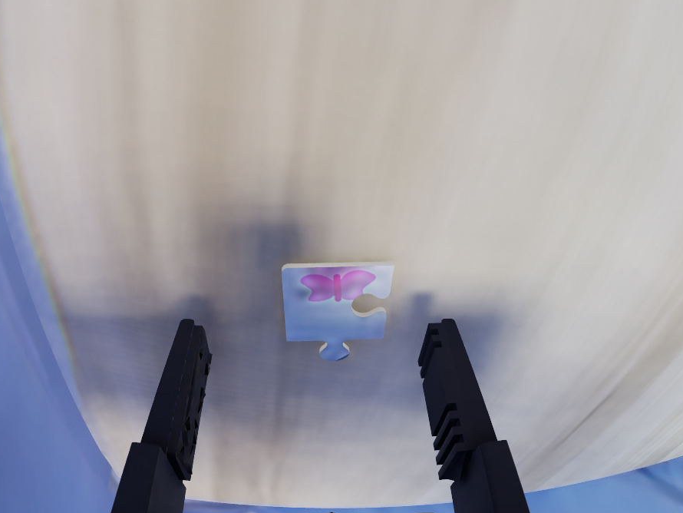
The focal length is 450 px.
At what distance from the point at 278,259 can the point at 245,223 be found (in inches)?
0.56

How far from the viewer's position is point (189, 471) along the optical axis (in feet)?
0.289

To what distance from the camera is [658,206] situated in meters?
0.114

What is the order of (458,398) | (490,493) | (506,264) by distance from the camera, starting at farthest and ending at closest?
1. (506,264)
2. (458,398)
3. (490,493)

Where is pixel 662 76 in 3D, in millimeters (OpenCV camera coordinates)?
(83, -45, 87)

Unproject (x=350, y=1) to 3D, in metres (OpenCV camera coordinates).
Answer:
(0.002, -0.049, 0.076)

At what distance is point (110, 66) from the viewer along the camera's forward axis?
0.079m

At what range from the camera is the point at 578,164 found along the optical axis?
0.103 m

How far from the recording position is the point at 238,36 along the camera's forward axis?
0.258 feet

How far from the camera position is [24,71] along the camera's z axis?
0.076m

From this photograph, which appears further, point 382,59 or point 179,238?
point 179,238

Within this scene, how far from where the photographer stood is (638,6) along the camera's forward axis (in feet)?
0.250

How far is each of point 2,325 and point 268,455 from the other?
0.134m

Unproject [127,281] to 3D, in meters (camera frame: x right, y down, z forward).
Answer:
(-0.061, 0.007, 0.117)

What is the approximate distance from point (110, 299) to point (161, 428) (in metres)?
0.054

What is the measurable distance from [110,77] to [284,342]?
0.092 meters

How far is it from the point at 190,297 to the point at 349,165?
6.0cm

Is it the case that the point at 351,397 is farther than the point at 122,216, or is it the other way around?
the point at 351,397

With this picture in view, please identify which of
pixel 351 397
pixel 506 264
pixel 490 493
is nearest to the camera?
pixel 490 493

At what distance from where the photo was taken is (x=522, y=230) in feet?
0.380

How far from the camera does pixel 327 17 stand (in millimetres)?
78

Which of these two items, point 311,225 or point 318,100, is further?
point 311,225

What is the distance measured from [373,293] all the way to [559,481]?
25.1cm
